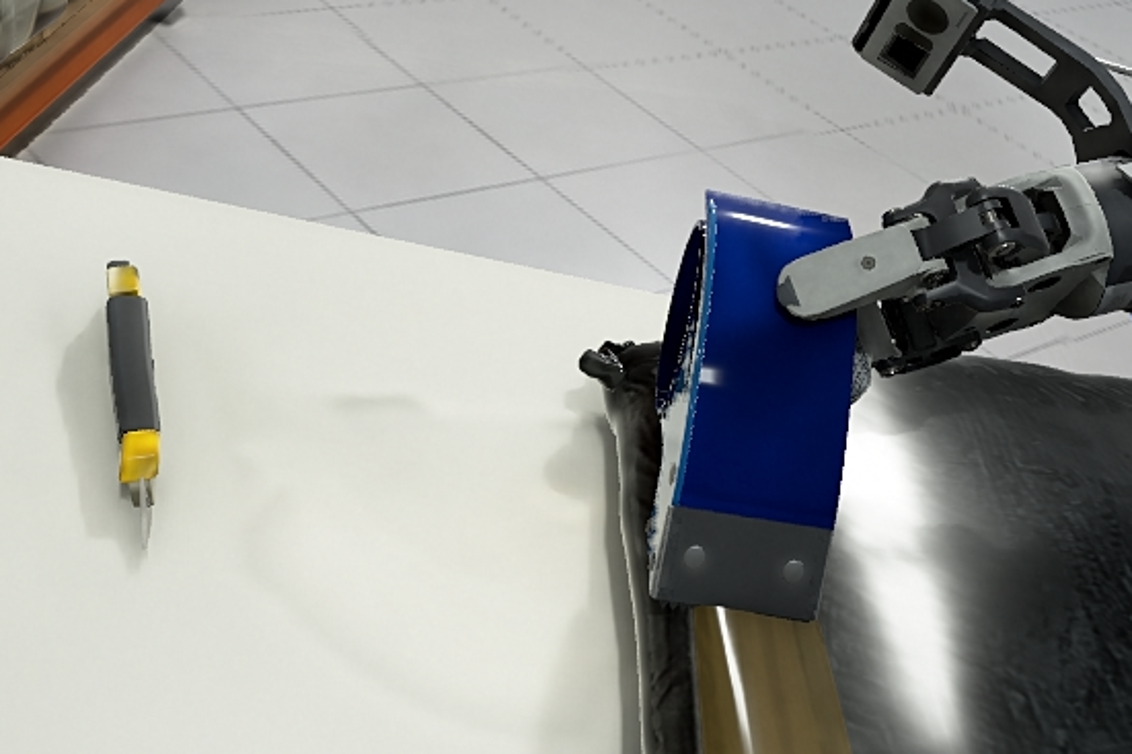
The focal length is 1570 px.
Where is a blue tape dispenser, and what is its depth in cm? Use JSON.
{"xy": [740, 391], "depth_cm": 52.8}
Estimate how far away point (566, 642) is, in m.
0.571
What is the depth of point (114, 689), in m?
0.513
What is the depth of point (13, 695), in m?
0.503
